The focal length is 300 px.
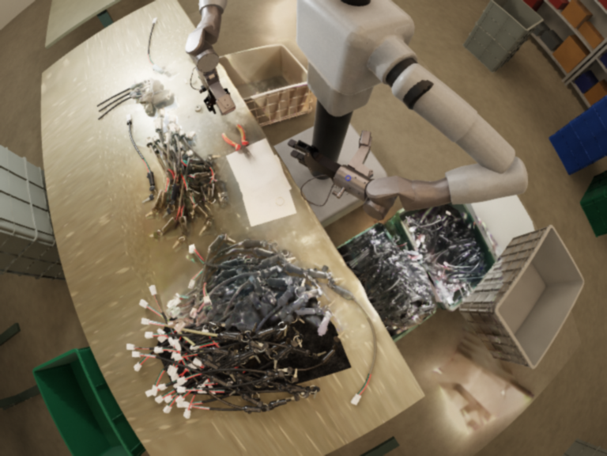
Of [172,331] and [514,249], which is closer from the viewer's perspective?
[172,331]

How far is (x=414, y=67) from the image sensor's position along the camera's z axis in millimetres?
495

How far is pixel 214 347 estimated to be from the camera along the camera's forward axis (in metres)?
0.745

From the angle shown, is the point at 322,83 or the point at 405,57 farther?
the point at 322,83

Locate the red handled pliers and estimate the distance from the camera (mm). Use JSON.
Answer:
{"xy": [243, 132], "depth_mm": 950}

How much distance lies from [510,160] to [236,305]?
0.758m

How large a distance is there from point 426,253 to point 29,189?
6.939ft

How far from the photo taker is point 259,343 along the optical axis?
0.740 m

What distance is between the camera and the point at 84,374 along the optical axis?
45.40 inches

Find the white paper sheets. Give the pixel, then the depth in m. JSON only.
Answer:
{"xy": [267, 185], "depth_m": 0.924}

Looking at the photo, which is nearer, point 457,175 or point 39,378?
point 457,175

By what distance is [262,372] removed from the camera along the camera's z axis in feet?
2.439

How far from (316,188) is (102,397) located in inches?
55.54

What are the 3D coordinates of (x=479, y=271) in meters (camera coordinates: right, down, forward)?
(0.965, 0.236, 1.412)

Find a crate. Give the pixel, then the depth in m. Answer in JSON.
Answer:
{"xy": [538, 267], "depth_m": 1.272}

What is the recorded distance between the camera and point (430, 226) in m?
1.465

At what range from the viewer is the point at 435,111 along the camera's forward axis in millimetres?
514

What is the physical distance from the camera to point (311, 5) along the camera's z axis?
0.530m

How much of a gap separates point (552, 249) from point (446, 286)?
2.010ft

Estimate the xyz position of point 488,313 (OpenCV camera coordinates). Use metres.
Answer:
(0.766, 0.351, 1.020)
